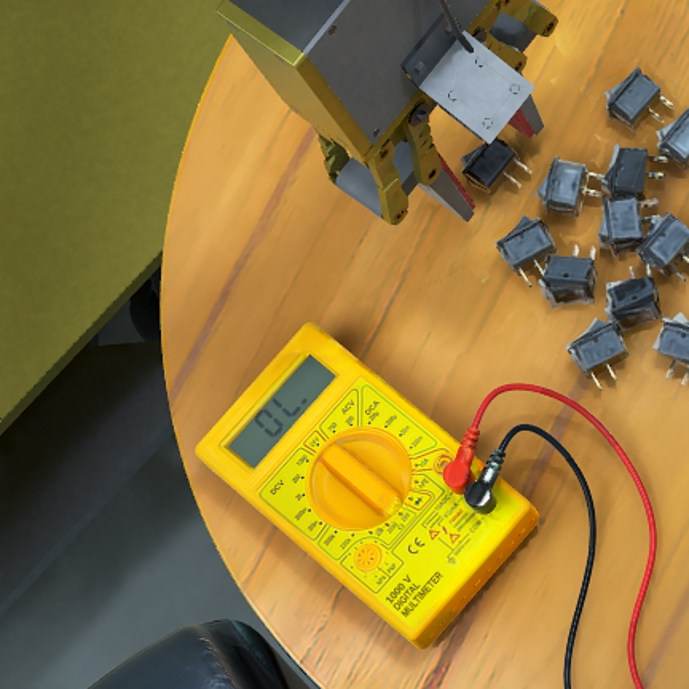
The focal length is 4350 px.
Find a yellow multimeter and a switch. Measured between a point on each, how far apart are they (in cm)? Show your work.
Yellow multimeter: pixel (391, 485), depth ≈ 167.5 cm
Switch: pixel (493, 158), depth ≈ 172.0 cm
Difference across the image ≈ 13.3 cm
Depth difference = 172.0 - 167.5 = 4.5 cm
Total distance = √(difference across the image² + depth difference²) = √(13.3² + 4.5²) = 14.0 cm
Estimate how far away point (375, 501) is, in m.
1.669
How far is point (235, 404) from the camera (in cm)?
169.9
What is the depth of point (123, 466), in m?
2.174
